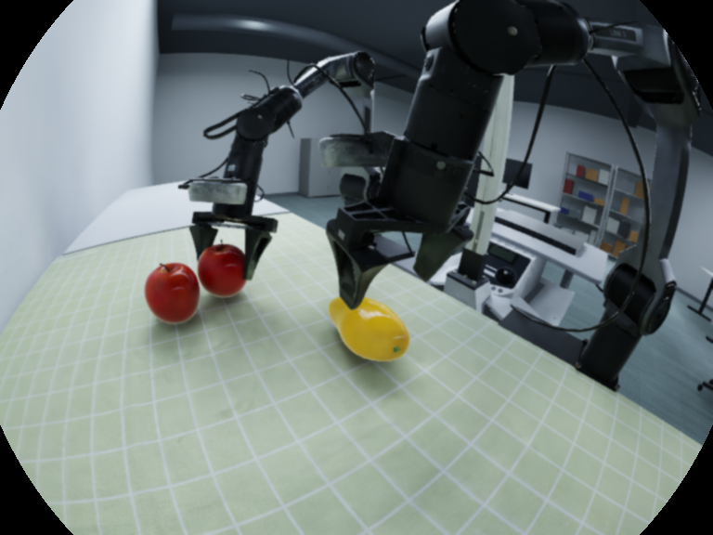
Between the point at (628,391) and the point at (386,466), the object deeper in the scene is the point at (628,391).
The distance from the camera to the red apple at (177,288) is 27.4 cm.
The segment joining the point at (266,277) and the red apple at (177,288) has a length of 18.3 cm.
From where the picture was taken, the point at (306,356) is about 28.7 cm away.
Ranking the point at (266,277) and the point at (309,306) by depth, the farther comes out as the point at (266,277).
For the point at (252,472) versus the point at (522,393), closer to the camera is the point at (252,472).
